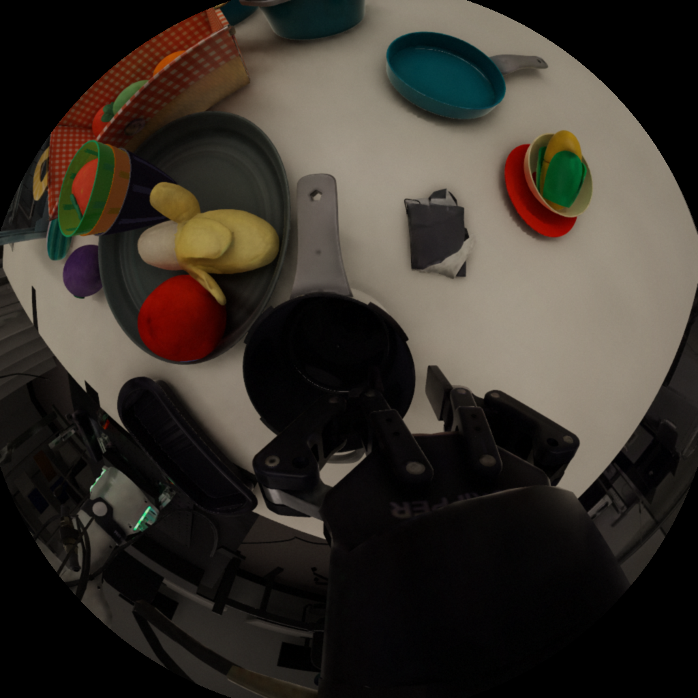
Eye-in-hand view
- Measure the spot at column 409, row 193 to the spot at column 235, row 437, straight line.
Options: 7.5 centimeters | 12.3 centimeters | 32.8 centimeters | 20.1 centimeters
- 32.8 centimeters
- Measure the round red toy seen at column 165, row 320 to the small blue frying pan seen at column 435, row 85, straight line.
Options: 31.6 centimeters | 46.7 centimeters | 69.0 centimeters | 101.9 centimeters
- 31.6 centimeters
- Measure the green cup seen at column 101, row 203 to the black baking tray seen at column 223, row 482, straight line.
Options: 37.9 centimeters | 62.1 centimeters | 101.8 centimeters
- 37.9 centimeters
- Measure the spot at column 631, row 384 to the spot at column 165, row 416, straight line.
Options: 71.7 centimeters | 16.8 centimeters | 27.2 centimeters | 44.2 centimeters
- 71.7 centimeters
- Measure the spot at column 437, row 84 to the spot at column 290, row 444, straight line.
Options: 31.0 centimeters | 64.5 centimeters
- 31.0 centimeters
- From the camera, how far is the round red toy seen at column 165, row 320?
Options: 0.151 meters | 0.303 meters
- 0.151 meters
